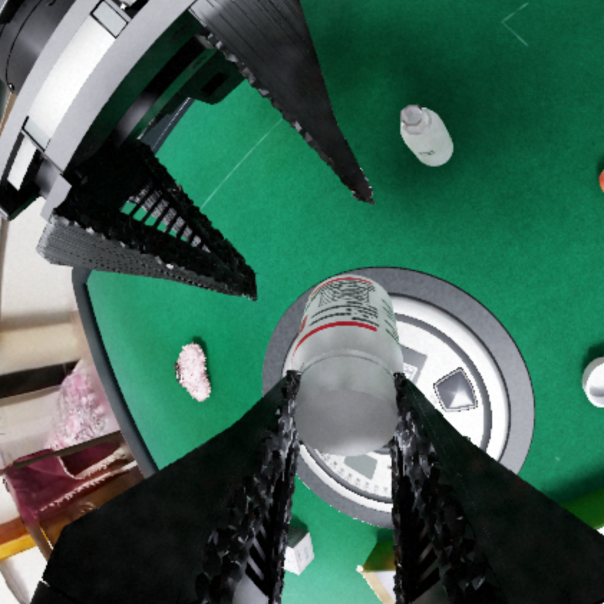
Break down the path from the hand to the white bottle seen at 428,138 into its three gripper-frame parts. The fingertips need to go 0.043 metres to the right, 0.066 metres up and 0.125 metres forward.
